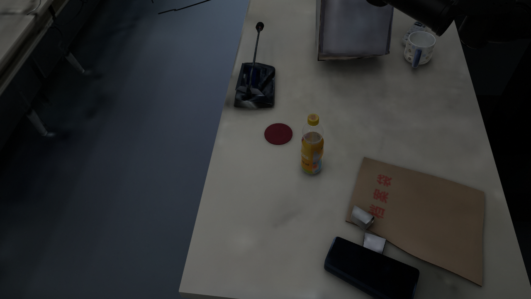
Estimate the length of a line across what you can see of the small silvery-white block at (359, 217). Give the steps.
True size ≈ 5.8 cm
Edge pixels: (351, 213), (371, 224)
Size in pixels = sqrt((371 - 351)^2 + (224 - 213)^2) = 23 px
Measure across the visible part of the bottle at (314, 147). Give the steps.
True size ≈ 6.4 cm
Edge pixels: (300, 147), (323, 147)
Size in pixels = 323 - 300 = 23 px
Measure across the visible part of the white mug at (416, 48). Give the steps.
True size ≈ 9.5 cm
Edge pixels: (406, 45), (432, 53)
Size in pixels = sqrt((432 - 406)^2 + (53 - 45)^2) = 27 px
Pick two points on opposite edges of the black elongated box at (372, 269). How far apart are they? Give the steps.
True size ≈ 10.1 cm
Edge pixels: (363, 292), (379, 253)
Size in pixels = sqrt((379 - 363)^2 + (292 - 253)^2) = 42 px
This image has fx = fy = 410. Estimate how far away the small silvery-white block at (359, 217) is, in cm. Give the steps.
Depth = focal length * true size / size in pixels = 410 * 5.8 / 23 = 103.4 cm
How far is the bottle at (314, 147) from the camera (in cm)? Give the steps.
Depth = focal length * true size / size in pixels = 410 * 6.4 / 23 = 114.1 cm
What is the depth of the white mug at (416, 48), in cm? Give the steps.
Depth = focal length * true size / size in pixels = 410 * 9.5 / 27 = 144.3 cm
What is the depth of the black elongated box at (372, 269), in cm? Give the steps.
Depth = focal length * true size / size in pixels = 410 * 10.1 / 42 = 98.6 cm
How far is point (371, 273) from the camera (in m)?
0.975
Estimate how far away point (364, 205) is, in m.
1.130
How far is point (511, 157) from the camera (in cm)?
174.6
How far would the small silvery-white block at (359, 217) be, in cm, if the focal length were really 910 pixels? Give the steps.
Depth = focal length * true size / size in pixels = 910 * 5.8 / 23 = 229.5 cm
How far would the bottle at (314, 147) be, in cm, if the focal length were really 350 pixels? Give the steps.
Depth = focal length * true size / size in pixels = 350 * 6.4 / 23 = 97.4 cm
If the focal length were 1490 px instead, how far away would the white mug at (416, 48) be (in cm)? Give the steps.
Depth = focal length * true size / size in pixels = 1490 * 9.5 / 27 = 524.3 cm
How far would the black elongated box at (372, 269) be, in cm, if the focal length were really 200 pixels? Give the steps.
Depth = focal length * true size / size in pixels = 200 * 10.1 / 42 = 48.1 cm
